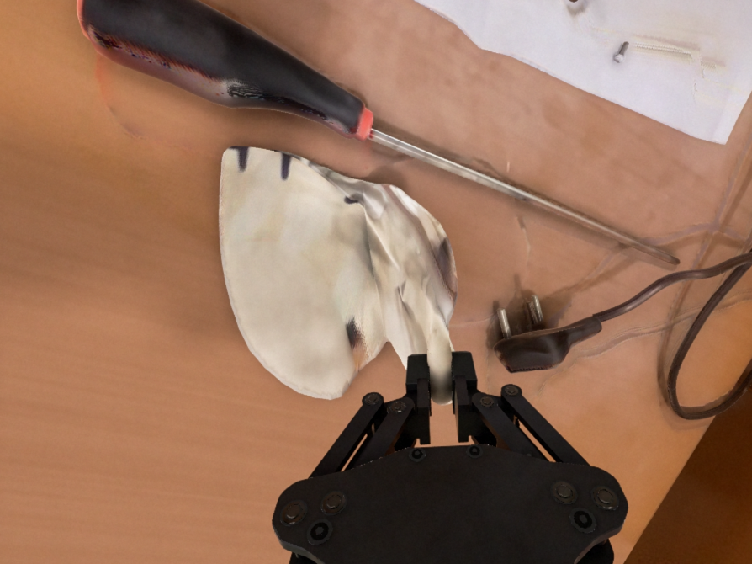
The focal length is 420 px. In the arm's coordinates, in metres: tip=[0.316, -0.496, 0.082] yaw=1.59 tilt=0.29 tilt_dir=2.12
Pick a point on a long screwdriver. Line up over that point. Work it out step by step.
Long screwdriver: pixel (159, 34)
Spot straight below the gripper: (399, 288)
Error right in the image ≈ -0.090 m
Error up in the image ≈ 0.131 m
Image right, in the arm's axes = (cos(yaw), sin(yaw)) = (cos(1.59), sin(1.59)) = (-0.019, 1.000)
Image up, in the arm's axes = (-sin(yaw), cos(yaw)) = (-1.000, -0.019)
Move = error right × image right + error up × image up = -0.090 × (-0.019, 1.000) + 0.131 × (-1.000, -0.019) = (-0.129, -0.092) m
Goal = tip + move = (0.316, -0.496) + (-0.129, -0.092) = (0.187, -0.588) m
Length of the move = √((-0.129)² + (-0.092)²) = 0.158 m
Lined up already (within 0.02 m)? 0.158 ≥ 0.02, so no
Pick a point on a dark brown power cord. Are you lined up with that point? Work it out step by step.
Dark brown power cord: pixel (514, 353)
Spot straight below the gripper: (399, 288)
Error right in the image ≈ 0.060 m
Error up in the image ≈ -0.040 m
Image right, in the arm's axes = (cos(yaw), sin(yaw)) = (cos(1.59), sin(1.59)) = (-0.019, 1.000)
Image up, in the arm's axes = (-sin(yaw), cos(yaw)) = (-1.000, -0.019)
Move = error right × image right + error up × image up = 0.060 × (-0.019, 1.000) + (-0.040) × (-1.000, -0.019) = (0.039, 0.061) m
Goal = tip + move = (0.316, -0.496) + (0.039, 0.061) = (0.355, -0.435) m
Length of the move = √(0.039² + 0.061²) = 0.072 m
Lined up (within 0.02 m)? 0.072 ≥ 0.02, so no
